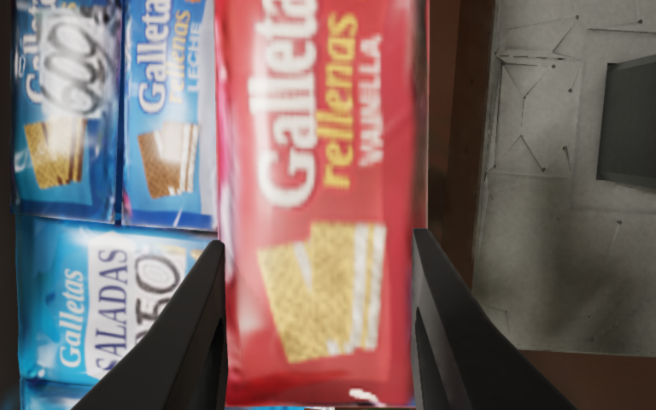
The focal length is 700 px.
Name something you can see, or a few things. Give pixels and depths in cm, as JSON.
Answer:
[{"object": "blue sandwich cookie pack", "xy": [72, 90], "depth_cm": 26.2}]

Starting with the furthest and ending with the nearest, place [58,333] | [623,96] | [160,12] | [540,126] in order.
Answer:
[540,126]
[623,96]
[58,333]
[160,12]

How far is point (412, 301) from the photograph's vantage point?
0.441 feet

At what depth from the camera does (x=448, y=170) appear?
90.9 cm

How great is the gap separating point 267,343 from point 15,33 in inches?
7.56

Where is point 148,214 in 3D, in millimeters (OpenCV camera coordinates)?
(-71, 4, 275)

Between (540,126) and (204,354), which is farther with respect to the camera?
(540,126)

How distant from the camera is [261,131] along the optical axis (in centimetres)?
12.8

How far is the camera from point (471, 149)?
2.545 ft

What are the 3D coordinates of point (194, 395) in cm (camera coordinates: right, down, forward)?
(-2.4, 3.5, 12.6)

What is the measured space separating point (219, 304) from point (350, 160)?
0.04 m

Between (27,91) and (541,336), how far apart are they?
24.69 inches

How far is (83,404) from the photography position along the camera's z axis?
0.09m

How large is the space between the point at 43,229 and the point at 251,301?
0.584ft

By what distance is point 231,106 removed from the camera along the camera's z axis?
130 millimetres

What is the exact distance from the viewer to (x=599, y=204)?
74.1cm

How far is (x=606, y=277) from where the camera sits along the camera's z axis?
746 millimetres
